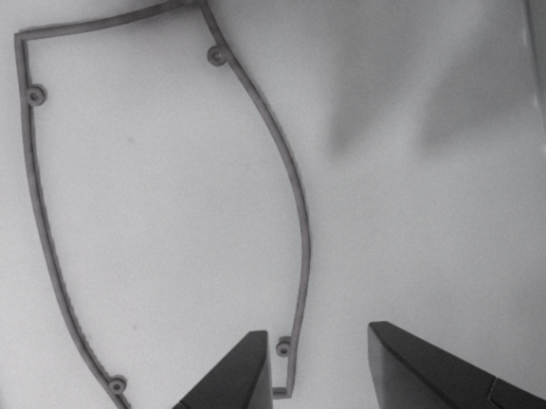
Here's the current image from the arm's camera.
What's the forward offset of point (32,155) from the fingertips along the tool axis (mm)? 57mm
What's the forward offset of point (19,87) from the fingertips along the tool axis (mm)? 57mm
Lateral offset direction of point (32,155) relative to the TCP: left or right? Left
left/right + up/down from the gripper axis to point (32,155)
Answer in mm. 83mm left, then 35mm up
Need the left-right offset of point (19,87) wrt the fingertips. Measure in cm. 8cm left
